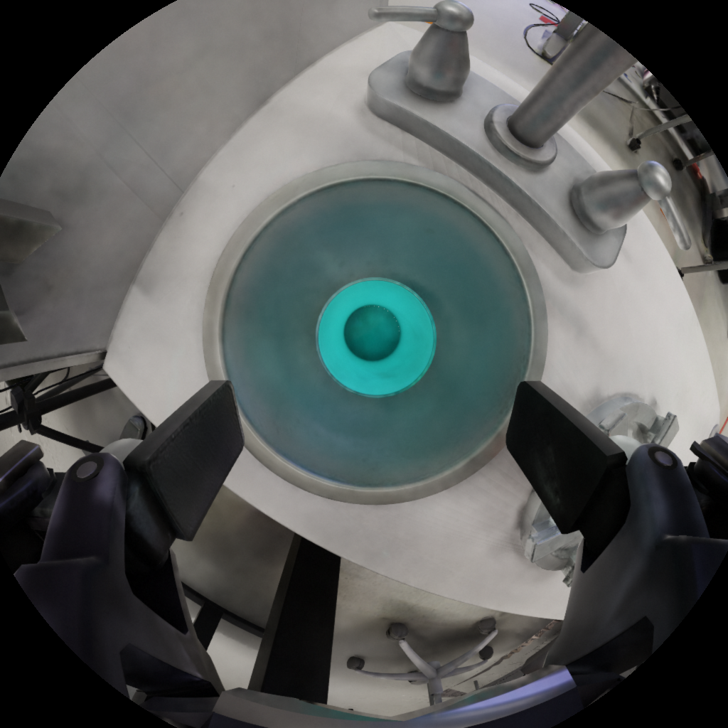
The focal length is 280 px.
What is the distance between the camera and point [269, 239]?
4.7 inches
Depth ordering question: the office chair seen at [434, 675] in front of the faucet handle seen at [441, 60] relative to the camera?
no
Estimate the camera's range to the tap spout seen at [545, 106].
2.3 inches
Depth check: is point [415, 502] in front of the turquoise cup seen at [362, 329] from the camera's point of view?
yes
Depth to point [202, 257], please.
4.5 inches
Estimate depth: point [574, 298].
4.6 inches
